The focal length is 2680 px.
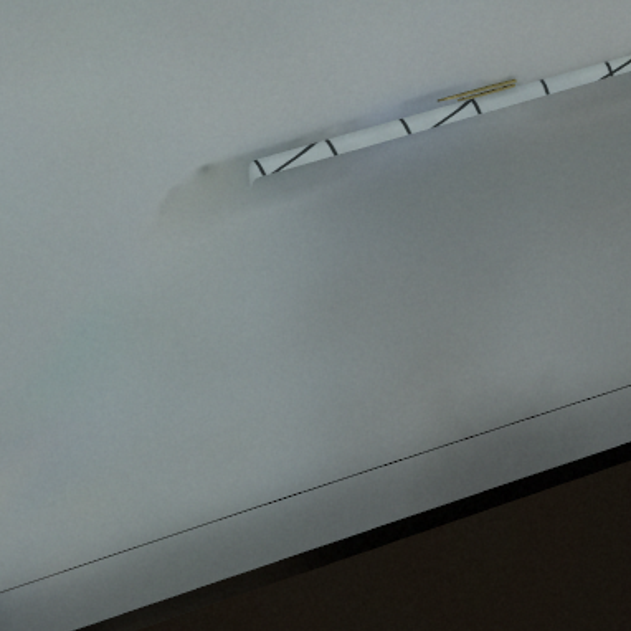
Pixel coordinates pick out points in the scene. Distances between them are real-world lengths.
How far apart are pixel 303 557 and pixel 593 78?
2.126ft

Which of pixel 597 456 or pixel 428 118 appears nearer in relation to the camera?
pixel 428 118

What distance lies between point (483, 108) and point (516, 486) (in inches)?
20.71

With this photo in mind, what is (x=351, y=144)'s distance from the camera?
9.239ft

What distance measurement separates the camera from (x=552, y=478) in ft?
10.44

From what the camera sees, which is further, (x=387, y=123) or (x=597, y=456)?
(x=597, y=456)

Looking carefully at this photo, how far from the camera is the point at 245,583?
3054mm

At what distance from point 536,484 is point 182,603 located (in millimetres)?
452

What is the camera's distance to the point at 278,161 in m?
2.79

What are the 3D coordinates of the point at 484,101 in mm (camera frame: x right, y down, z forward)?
(182, -230, 2864)

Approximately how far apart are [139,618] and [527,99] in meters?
0.72

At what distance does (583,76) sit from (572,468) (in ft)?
1.74

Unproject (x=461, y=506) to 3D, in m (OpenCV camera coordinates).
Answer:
(0.172, 0.224, 3.147)

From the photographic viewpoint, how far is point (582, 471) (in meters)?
3.19

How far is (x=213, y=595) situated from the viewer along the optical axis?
304.0cm

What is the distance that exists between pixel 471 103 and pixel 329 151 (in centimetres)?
16.9

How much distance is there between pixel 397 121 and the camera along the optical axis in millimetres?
2831

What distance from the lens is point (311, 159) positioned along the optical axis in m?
2.80

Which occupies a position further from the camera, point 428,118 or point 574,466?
point 574,466

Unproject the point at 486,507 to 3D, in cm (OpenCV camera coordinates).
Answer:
(20.0, 22.5, 314.2)

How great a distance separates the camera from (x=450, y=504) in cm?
315.0
